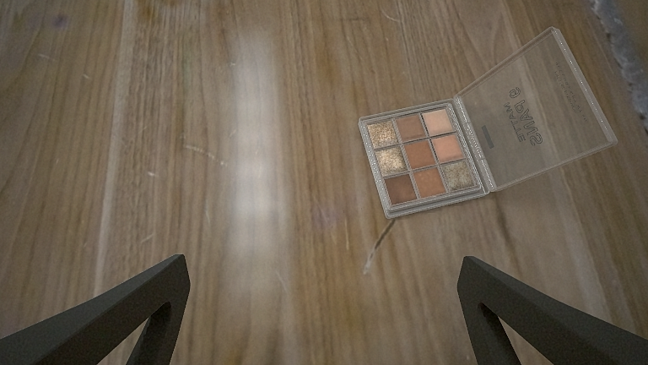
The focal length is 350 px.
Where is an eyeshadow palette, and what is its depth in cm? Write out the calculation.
Position in the image: (410, 166)
Opposite edges: (460, 90), (507, 188)
Apparent size = sqrt((507 - 460)^2 + (188 - 90)^2) = 109 px
Actual size ≈ 6.9 cm
Depth = focal length * actual size / apparent size = 350 * 6.9 / 109 = 22.2 cm
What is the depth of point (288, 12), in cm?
26.2
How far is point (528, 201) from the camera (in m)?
0.222
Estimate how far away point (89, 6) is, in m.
0.260
